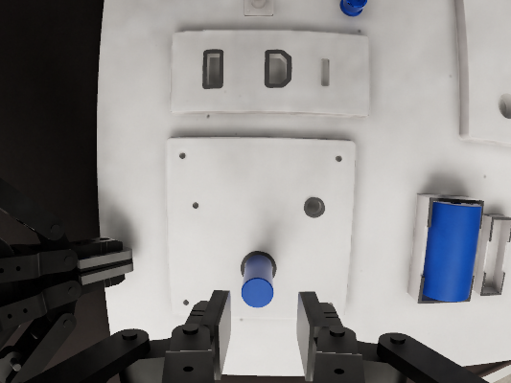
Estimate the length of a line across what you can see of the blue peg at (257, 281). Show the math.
Actual span: about 1.5 cm
Edge pixels: (242, 281), (273, 281)
Apparent span = 273 - 242 = 31 px
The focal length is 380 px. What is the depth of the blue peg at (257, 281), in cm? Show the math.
Depth = focal length * actual span / apparent span = 380 * 1.5 / 31 = 18.4 cm
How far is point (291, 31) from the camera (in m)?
0.195
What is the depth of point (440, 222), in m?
0.199
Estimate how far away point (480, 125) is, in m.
0.198
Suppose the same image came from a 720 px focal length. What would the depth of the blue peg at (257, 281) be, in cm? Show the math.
Depth = focal length * actual span / apparent span = 720 * 1.5 / 31 = 34.8 cm
